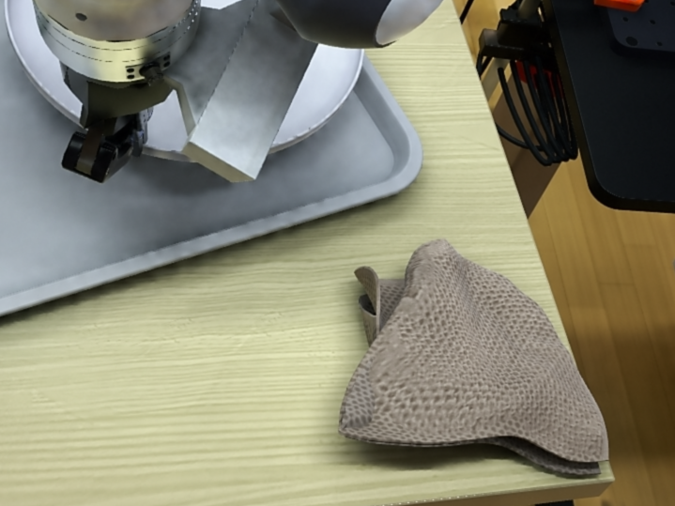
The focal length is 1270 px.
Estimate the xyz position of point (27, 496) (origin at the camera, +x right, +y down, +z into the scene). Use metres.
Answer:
(-0.187, 0.147, 0.765)

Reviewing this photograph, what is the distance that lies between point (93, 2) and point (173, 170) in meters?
0.33

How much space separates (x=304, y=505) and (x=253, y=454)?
0.05m

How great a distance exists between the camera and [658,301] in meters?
1.90

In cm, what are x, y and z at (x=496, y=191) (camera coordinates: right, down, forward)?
(12.3, -4.7, 98.7)

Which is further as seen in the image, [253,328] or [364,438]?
[253,328]

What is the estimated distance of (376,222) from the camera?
943mm

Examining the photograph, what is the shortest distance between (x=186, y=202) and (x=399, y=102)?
0.684 feet

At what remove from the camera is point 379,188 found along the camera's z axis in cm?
93.7

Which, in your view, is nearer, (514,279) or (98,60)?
(98,60)

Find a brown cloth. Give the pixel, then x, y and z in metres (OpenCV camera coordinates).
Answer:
(512, 372), at (0.117, 0.080, 0.850)

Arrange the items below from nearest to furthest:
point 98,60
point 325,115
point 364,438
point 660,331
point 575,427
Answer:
point 98,60 → point 364,438 → point 575,427 → point 325,115 → point 660,331

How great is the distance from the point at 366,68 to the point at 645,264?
1.05 metres

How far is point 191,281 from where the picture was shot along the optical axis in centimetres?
87.8

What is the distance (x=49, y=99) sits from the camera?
0.86m

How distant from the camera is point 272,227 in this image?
2.936ft

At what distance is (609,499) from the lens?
1685 millimetres

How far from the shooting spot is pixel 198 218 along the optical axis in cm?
90.4
